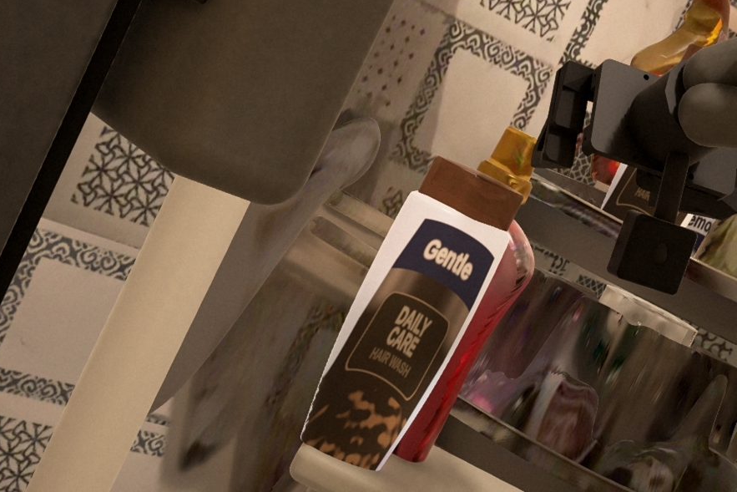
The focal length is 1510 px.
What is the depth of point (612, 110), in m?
0.946
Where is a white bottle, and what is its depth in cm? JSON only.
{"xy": [404, 308], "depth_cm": 101.0}
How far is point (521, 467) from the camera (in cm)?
133.0
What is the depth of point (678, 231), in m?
0.912
